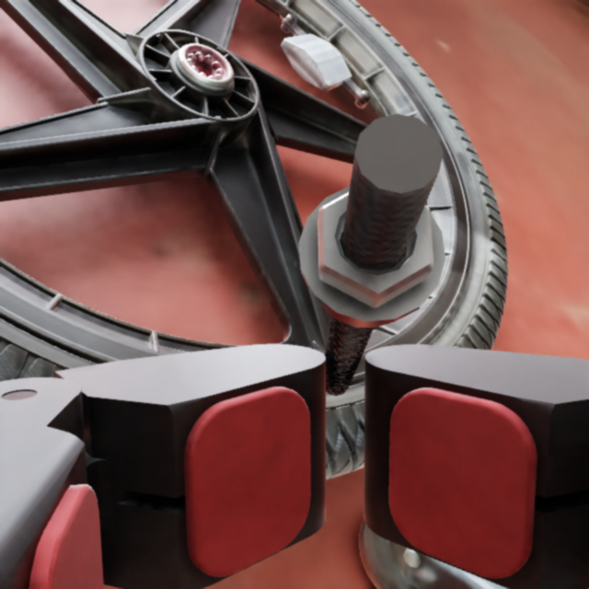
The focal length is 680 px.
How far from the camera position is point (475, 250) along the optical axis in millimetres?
462

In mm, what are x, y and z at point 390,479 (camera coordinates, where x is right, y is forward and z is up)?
(20, 140, -38)

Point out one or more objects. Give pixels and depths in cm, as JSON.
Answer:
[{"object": "dark axle rod", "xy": [361, 226], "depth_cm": 7.6}]

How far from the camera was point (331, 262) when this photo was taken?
0.281ft

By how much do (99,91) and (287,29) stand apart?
0.216m

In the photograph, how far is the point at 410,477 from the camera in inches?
5.38

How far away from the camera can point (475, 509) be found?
0.128 metres

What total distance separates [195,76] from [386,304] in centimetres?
33.9

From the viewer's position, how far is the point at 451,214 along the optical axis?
47.9cm

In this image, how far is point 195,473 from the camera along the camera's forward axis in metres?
0.121

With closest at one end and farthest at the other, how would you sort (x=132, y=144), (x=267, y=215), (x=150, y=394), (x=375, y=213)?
1. (x=375, y=213)
2. (x=150, y=394)
3. (x=132, y=144)
4. (x=267, y=215)

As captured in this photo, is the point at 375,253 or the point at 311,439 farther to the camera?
the point at 311,439

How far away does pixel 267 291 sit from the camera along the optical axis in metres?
0.373

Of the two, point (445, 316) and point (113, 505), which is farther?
point (445, 316)

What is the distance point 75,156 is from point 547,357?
0.910 feet

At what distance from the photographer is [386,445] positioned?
0.143m

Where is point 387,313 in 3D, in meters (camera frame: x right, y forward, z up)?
(0.012, 0.089, -0.002)

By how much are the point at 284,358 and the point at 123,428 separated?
0.040m
